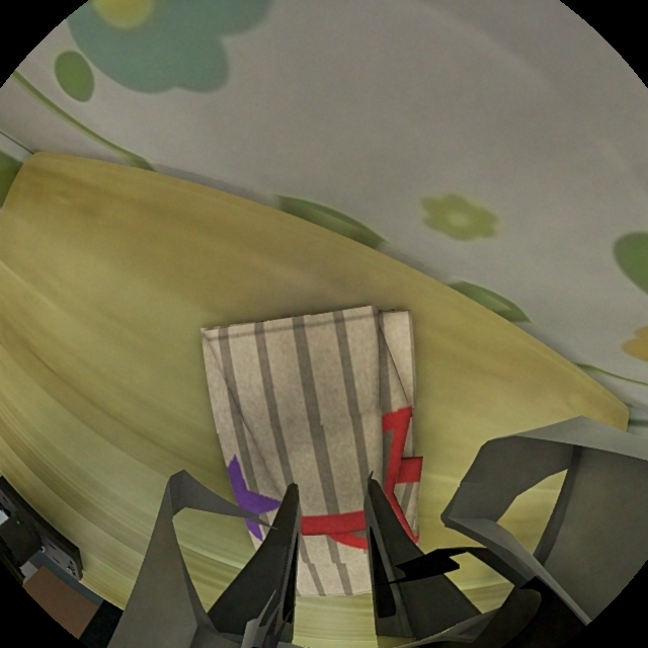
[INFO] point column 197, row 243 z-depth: 7.4 in.
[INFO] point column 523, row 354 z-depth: 8.3 in.
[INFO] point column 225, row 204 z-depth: 7.5 in.
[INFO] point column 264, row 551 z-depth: 2.4 in.
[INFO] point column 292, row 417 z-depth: 6.9 in.
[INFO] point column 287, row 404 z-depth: 6.9 in.
